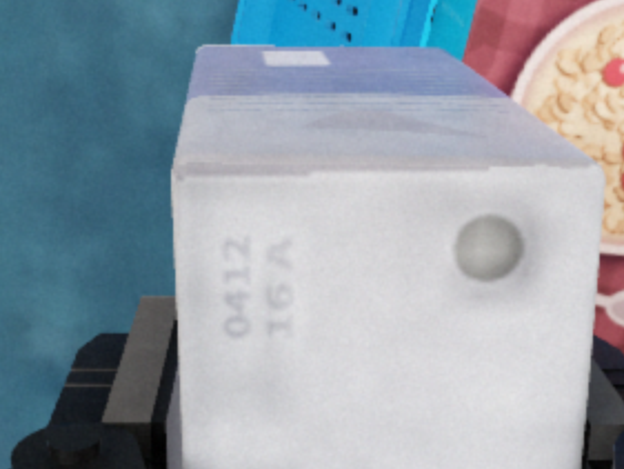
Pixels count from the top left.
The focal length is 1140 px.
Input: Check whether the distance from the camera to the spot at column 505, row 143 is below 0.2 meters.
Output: Yes
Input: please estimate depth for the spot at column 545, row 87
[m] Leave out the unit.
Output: 0.260
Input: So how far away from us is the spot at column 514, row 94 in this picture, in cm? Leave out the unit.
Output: 26.0
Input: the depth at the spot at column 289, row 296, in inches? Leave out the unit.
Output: 4.2
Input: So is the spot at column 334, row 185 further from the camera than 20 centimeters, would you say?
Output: No
